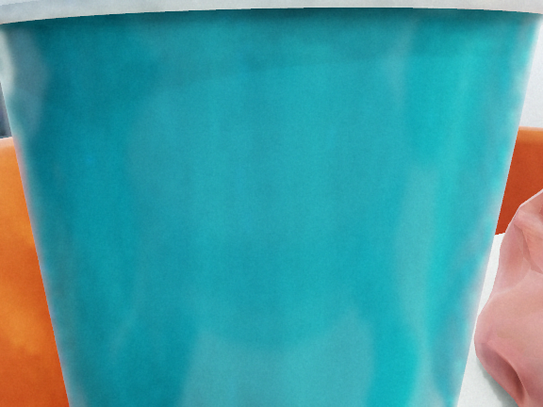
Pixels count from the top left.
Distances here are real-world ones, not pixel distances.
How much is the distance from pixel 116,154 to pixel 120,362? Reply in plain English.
They're about 29 mm apart.
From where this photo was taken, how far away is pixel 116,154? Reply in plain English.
About 69 mm from the camera.
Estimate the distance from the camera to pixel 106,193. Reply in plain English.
It's roughly 71 mm from the lens.
